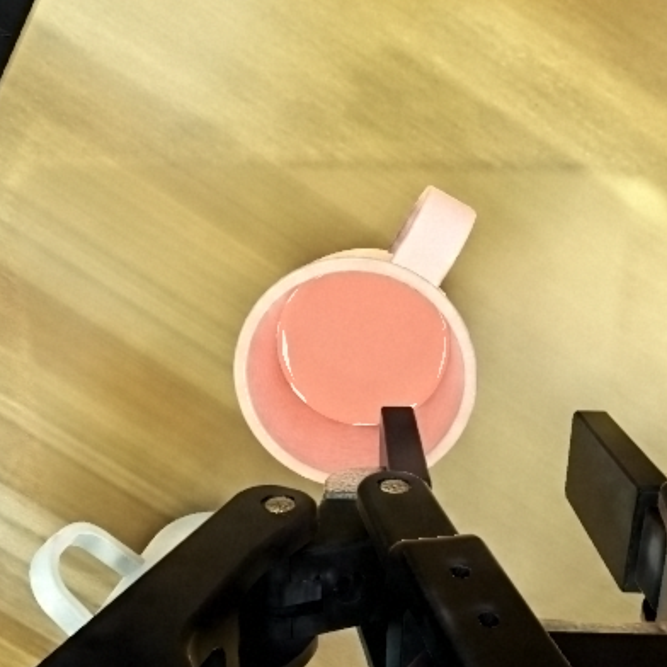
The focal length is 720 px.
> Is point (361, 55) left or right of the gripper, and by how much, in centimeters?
Around 2.9 cm to the left.
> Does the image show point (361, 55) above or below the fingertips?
In the image, point (361, 55) is above the fingertips.
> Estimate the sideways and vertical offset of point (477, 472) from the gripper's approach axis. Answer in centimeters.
Shift 1.5 cm to the right and 5.1 cm down.
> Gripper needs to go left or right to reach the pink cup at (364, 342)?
Looks like left.
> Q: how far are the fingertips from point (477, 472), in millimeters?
My estimate: 103 mm.
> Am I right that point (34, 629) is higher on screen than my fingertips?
No.
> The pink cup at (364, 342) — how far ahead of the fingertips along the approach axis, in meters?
0.058 m forward.
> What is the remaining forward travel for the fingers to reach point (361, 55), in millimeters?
Roughly 93 mm.
